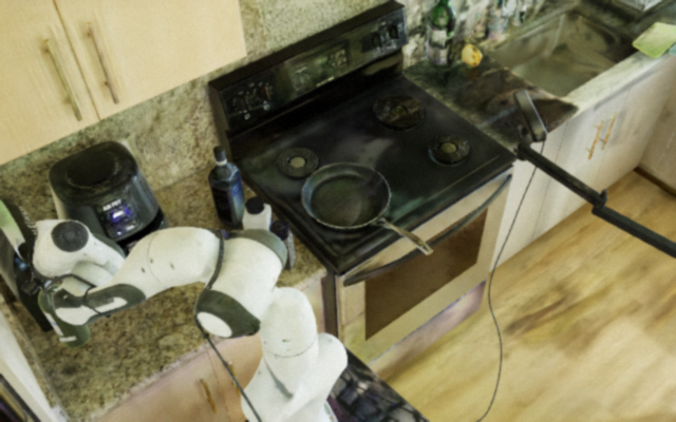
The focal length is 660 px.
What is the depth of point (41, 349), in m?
1.80
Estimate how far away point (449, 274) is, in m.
2.43
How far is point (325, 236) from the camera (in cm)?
199.1
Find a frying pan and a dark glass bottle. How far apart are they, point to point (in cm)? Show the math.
Frying pan: pixel (332, 194), depth ≈ 207.7 cm
Dark glass bottle: pixel (230, 196), depth ≈ 196.2 cm
Gap in the image plane ≈ 30.3 cm
Depth gap = 207.7 − 196.2 = 11.5 cm
Distance = √(gap in the image plane² + depth gap²) = √(30.3² + 11.5²) = 32.4 cm
